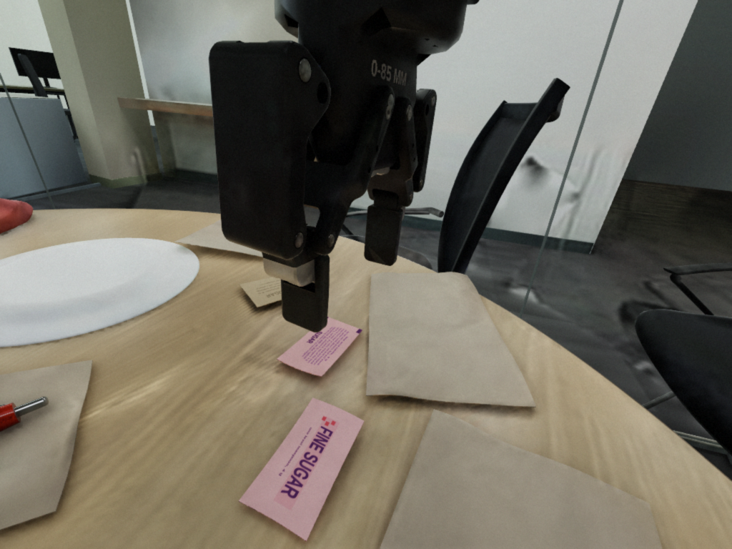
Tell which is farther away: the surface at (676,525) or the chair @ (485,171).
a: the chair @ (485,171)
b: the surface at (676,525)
a
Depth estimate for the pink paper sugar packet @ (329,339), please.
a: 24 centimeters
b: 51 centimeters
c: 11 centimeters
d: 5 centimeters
a
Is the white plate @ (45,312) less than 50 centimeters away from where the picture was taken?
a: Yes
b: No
a
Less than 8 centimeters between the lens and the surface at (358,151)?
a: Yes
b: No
b
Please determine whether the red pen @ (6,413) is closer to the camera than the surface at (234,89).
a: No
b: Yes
a
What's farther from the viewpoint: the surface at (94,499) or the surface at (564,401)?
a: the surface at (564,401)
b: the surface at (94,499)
a
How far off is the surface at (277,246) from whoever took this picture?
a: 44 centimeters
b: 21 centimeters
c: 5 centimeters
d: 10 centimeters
d
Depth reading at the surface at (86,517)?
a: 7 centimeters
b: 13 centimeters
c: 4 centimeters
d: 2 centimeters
b
